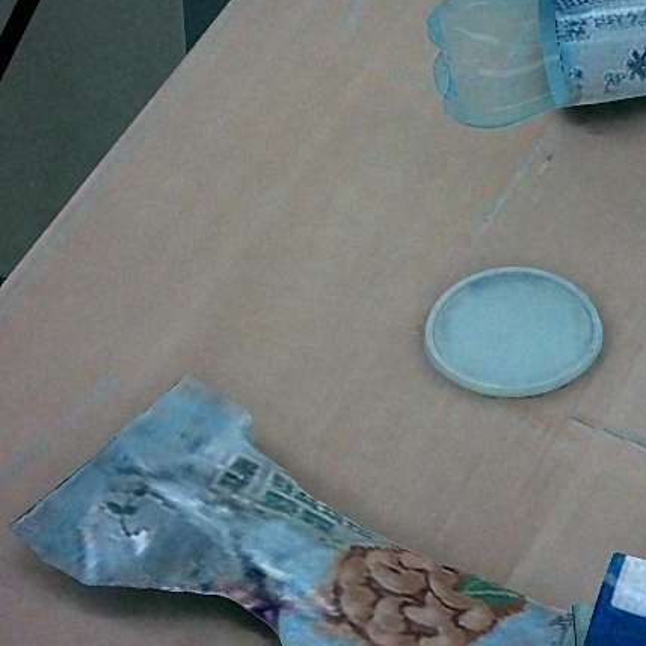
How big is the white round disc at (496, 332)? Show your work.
Physical span: about 7.4 cm
Opposite edges: (424, 332), (602, 332)
Span in pixels = 602 - 424 = 178 px
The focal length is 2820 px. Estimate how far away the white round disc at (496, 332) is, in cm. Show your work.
Depth = focal length * physical span / span in pixels = 2820 * 7.4 / 178 = 117.2 cm
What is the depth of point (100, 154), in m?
2.15
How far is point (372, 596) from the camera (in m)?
1.04
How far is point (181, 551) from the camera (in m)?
1.07
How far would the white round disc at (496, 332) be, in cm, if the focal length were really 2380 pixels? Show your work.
Depth = focal length * physical span / span in pixels = 2380 * 7.4 / 178 = 98.9 cm
